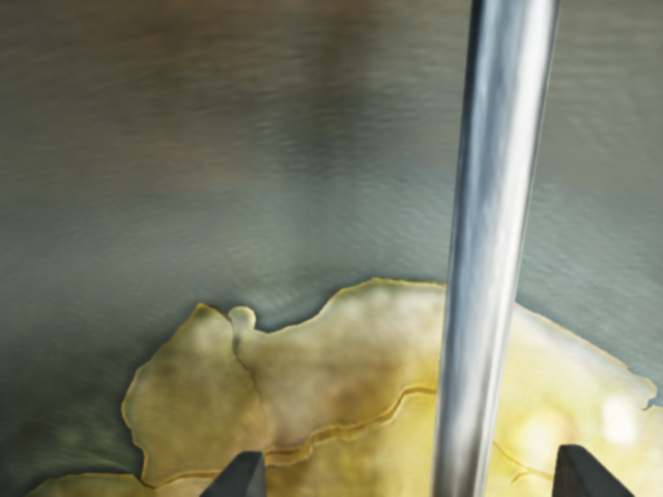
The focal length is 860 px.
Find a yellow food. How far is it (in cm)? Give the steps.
Location: (208, 405)
Opposite edges: (122, 413), (252, 375)
Span in pixels = sqrt((252 - 122)^2 + (413 - 375)^2) = 135 px
Actual span: about 3.0 cm
Depth = focal length * actual span / span in pixels = 860 * 3.0 / 135 = 19.1 cm
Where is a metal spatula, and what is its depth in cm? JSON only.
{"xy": [492, 69], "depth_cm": 7.0}
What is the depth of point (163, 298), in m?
0.173
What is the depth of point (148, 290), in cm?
17.1
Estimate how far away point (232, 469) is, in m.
0.106
